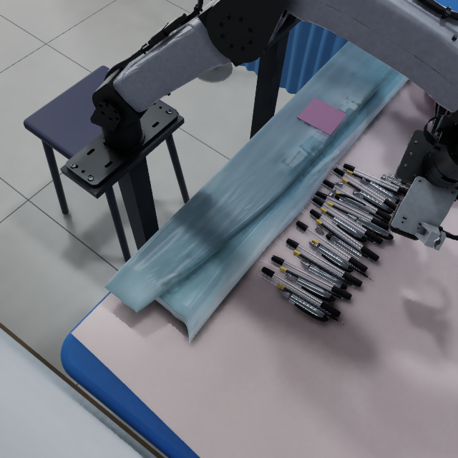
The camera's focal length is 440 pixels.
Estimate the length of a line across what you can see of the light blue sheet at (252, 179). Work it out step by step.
Real size ≈ 13.6 cm
Edges: (229, 160), (296, 216)
Apparent size = √((296 − 229)² + (216 − 160)²) = 87 px
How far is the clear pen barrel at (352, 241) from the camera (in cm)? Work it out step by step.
Real size ≈ 12.4 cm
Edges: (310, 210), (377, 259)
Apparent size = √((377 − 310)² + (259 − 210)²) = 83 px
Depth = focal length × real size / apparent size = 440 × 12.4 / 83 = 65.7 cm
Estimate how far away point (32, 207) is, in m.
1.544
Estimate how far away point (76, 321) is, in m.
1.346
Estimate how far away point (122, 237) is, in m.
1.339
